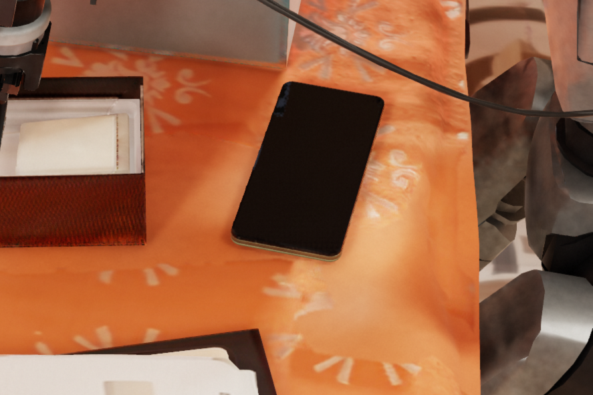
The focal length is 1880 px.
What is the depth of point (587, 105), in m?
1.22
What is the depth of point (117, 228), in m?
1.19
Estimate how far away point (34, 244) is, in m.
1.20
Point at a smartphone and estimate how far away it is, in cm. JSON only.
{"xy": [292, 174], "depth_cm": 123.6}
